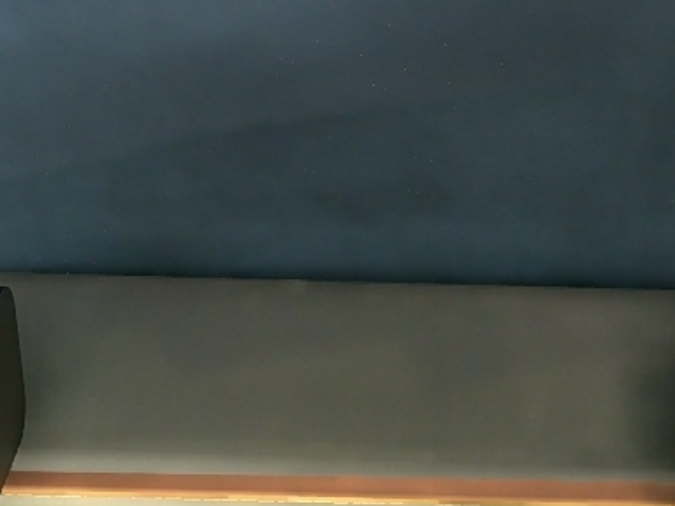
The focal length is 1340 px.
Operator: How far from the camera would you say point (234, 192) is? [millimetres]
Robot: roughly 187 millimeters
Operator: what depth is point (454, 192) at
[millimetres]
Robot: roughly 186 millimeters
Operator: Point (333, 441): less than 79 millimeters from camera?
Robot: nope
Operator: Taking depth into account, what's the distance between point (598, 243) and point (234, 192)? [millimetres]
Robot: roughly 52 millimeters
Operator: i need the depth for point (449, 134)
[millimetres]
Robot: roughly 180 millimeters
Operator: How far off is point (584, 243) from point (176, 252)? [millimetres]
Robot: roughly 59 millimeters
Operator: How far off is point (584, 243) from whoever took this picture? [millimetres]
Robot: roughly 191 millimeters
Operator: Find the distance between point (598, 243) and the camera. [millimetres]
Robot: roughly 191 millimeters
